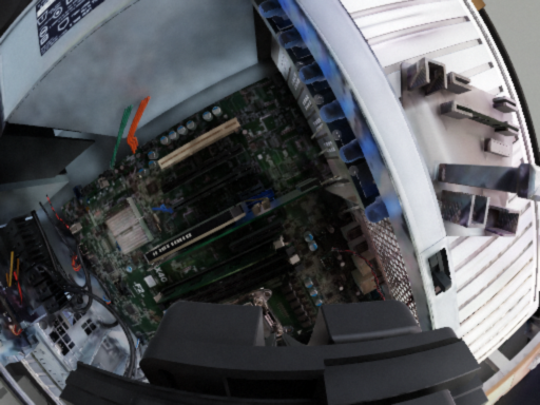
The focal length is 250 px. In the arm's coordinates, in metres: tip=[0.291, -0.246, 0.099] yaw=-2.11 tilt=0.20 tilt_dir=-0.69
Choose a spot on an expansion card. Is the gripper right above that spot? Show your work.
Expansion card: pixel (205, 234)
Where the gripper would land: (274, 272)
Offset right in the picture ≈ -0.052 m
Offset up in the picture ≈ 0.056 m
Picture right, in the arm's axes = (cos(yaw), sin(yaw)) = (cos(-2.11), sin(-2.11)) = (-0.513, -0.858)
Picture up, in the arm's axes = (-sin(yaw), cos(yaw)) = (0.858, -0.513)
Move = offset right * picture right + offset up * picture up = -0.052 * (-0.513, -0.858) + 0.056 * (0.858, -0.513) = (0.075, 0.016) m
Goal = tip + move = (0.291, -0.246) + (0.075, 0.016) = (0.366, -0.230) m
Distance to move = sqrt(0.075^2 + 0.016^2) = 0.077 m
Lined up (within 0.02 m)? 0.077 >= 0.02, so no
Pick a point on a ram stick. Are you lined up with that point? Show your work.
Ram stick: pixel (230, 267)
Where the gripper would land: (274, 272)
Offset right in the picture ≈ -0.042 m
Offset up in the picture ≈ 0.011 m
Picture right, in the arm's axes = (cos(yaw), sin(yaw)) = (cos(-2.11), sin(-2.11)) = (-0.513, -0.858)
Picture up, in the arm's axes = (-sin(yaw), cos(yaw)) = (0.858, -0.513)
Move = offset right * picture right + offset up * picture up = -0.042 * (-0.513, -0.858) + 0.011 * (0.858, -0.513) = (0.031, 0.030) m
Goal = tip + move = (0.291, -0.246) + (0.031, 0.030) = (0.322, -0.216) m
Distance to move = sqrt(0.031^2 + 0.030^2) = 0.043 m
Lined up (within 0.02 m)? 0.043 >= 0.02, so no
